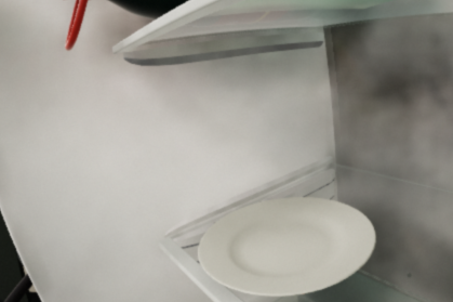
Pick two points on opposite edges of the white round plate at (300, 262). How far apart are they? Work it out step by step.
True size ≈ 15.1 cm
Edges: (197, 255), (376, 237)
Size in pixels = √((376 - 197)² + (255 - 237)²) = 180 px
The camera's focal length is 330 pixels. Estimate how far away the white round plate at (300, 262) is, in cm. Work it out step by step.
Distance from the camera = focal length · true size / size in pixels = 330 · 15.1 / 180 = 27.7 cm
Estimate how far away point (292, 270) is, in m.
0.25
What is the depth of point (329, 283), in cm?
20.9
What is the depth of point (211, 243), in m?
0.29
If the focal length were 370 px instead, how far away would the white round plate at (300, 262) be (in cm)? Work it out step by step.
Distance from the camera = focal length · true size / size in pixels = 370 · 15.1 / 180 = 31.0 cm
